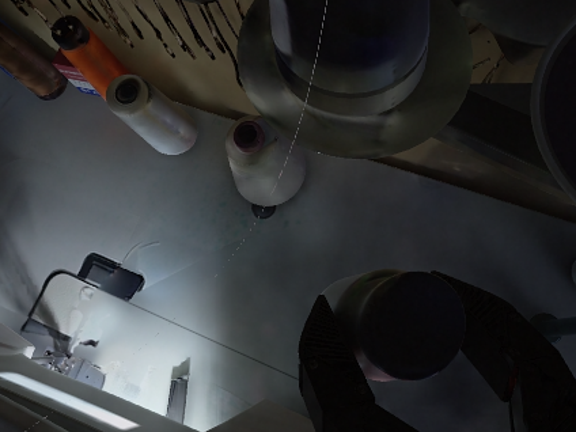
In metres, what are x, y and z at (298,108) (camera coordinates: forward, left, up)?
(0.207, -0.005, 0.048)

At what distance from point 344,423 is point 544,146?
5.19 inches

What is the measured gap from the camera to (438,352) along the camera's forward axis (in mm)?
217

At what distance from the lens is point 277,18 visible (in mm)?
172

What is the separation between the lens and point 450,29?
0.20 meters

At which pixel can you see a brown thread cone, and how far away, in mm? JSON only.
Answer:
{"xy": [18, 50], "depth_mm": 510}

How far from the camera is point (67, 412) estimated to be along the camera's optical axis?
0.855ft

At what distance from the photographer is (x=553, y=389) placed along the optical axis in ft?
0.66

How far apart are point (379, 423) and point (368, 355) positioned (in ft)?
0.12

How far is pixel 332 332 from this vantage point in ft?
0.75

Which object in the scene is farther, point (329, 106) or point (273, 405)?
point (273, 405)

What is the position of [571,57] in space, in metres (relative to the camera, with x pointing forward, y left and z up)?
(0.184, -0.112, 0.063)

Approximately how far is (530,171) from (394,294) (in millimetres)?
79

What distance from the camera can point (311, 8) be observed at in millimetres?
150

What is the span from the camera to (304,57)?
0.17 metres

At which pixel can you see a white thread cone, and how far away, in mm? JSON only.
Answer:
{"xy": [165, 121], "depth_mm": 467}

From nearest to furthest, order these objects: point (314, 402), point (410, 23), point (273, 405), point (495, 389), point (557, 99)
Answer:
point (410, 23) < point (557, 99) < point (314, 402) < point (495, 389) < point (273, 405)

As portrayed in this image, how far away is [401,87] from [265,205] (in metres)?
0.32

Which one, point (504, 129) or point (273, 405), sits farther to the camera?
point (273, 405)
